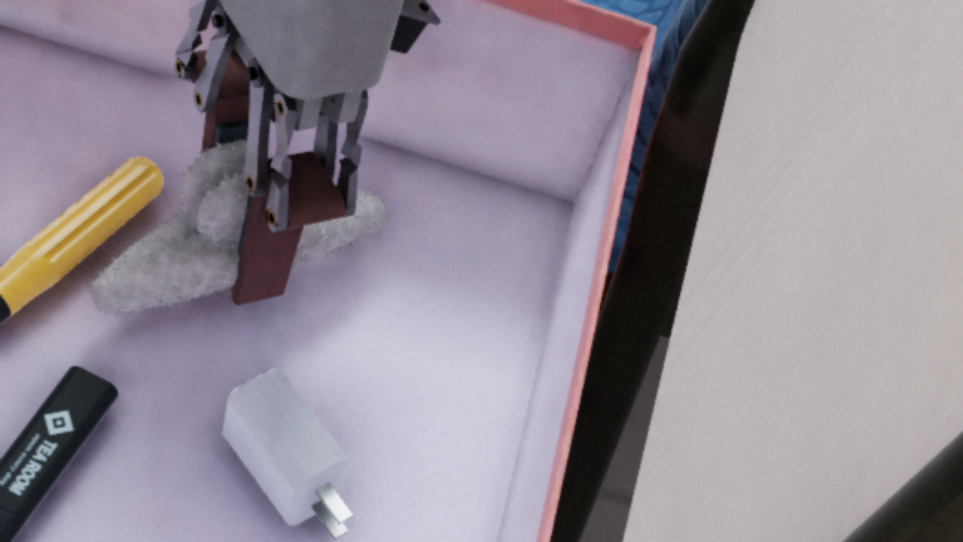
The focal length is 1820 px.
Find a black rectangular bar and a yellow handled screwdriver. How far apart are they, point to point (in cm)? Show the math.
Black rectangular bar: at (76, 392), depth: about 67.6 cm
Yellow handled screwdriver: at (113, 204), depth: about 71.8 cm
Offset in the image plane: about 7.3 cm
Depth offset = 71.8 - 67.6 = 4.2 cm
Distance = sqrt(offset in the image plane^2 + depth offset^2) = sqrt(7.3^2 + 4.2^2) = 8.4 cm
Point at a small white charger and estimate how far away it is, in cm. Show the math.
Position in the image: (310, 480)
Edge pixels: (241, 385), (347, 532)
Size in pixels = sqrt((347 - 241)^2 + (532 - 385)^2) = 181 px
Physical size: about 6.7 cm
Depth = focal length * physical size / size in pixels = 1820 * 6.7 / 181 = 67.4 cm
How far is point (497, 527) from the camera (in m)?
0.71
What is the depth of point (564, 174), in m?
0.79
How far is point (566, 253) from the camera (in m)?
0.77
